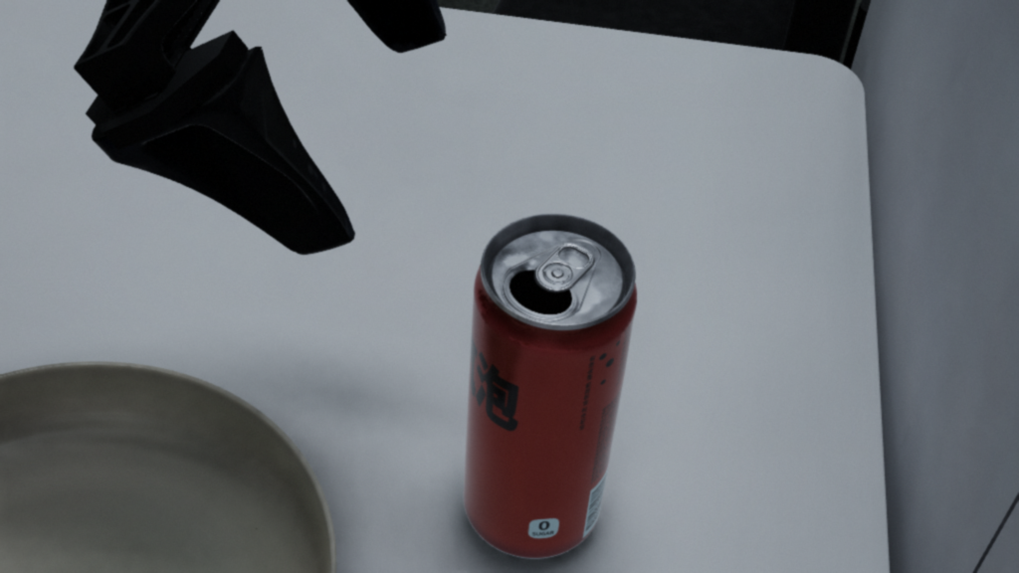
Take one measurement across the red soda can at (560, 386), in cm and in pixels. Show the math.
Actual size ≈ 5.6 cm
Endpoints: (468, 382), (621, 390)
Size in the image = sqrt((621 - 468)^2 + (390 - 382)^2) = 153 px
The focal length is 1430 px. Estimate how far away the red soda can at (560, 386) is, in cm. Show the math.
Distance from the camera = focal length * actual size / size in the image = 1430 * 5.6 / 153 = 52.3 cm
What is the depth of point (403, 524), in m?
0.59
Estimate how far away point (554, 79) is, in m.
0.79
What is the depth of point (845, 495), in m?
0.61
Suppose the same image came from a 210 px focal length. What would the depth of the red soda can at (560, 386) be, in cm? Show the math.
Distance from the camera = focal length * actual size / size in the image = 210 * 5.6 / 153 = 7.7 cm
